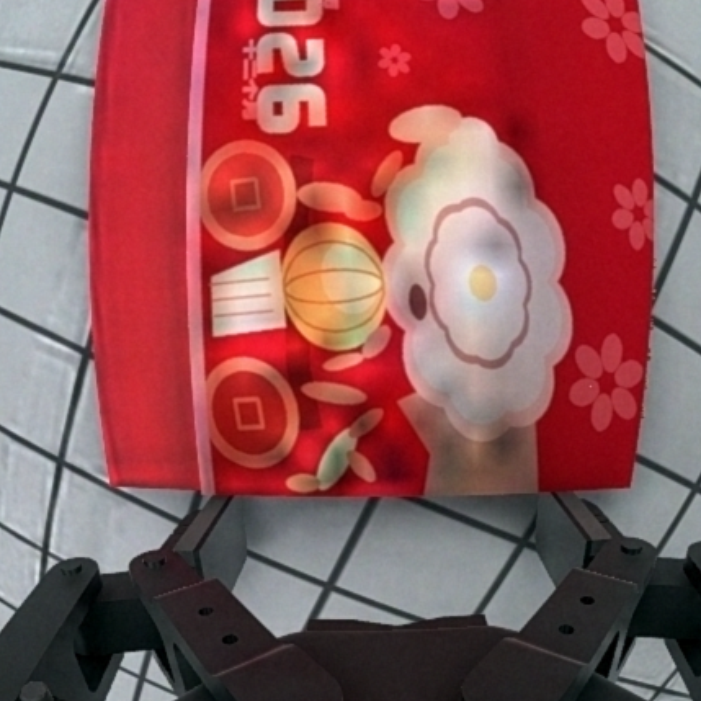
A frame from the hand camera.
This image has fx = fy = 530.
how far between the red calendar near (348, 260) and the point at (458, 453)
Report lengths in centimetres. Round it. Roughly 5 centimetres.
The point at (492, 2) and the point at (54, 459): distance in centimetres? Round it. Roughly 18 centimetres.
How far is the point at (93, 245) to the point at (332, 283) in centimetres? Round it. Roughly 7 centimetres.
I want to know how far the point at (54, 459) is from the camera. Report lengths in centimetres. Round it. Roughly 15 centimetres.
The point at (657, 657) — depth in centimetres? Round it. Roughly 15 centimetres.
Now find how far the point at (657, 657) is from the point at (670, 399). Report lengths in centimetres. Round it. Roughly 10 centimetres.
